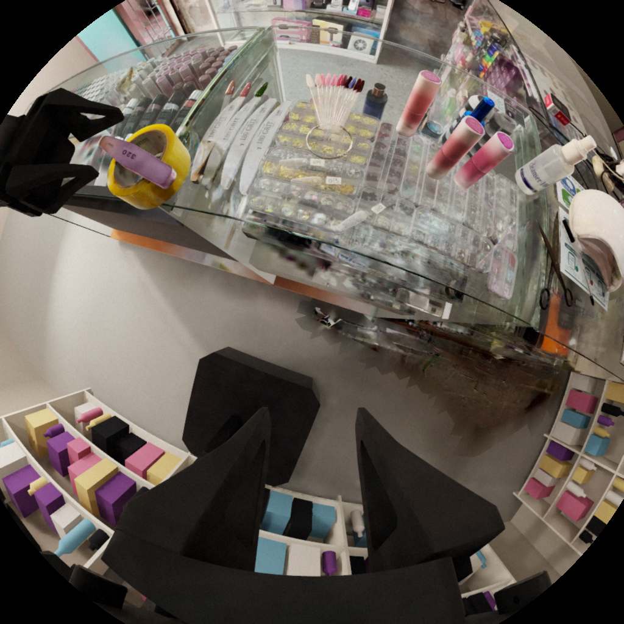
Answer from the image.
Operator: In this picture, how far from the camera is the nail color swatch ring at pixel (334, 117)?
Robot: about 24.4 cm
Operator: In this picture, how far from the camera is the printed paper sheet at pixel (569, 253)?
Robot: about 24.7 cm
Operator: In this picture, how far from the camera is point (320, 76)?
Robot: about 24.5 cm
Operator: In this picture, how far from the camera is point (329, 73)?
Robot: about 24.3 cm
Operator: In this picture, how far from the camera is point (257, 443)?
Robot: about 8.2 cm
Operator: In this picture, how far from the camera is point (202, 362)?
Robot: about 108.9 cm
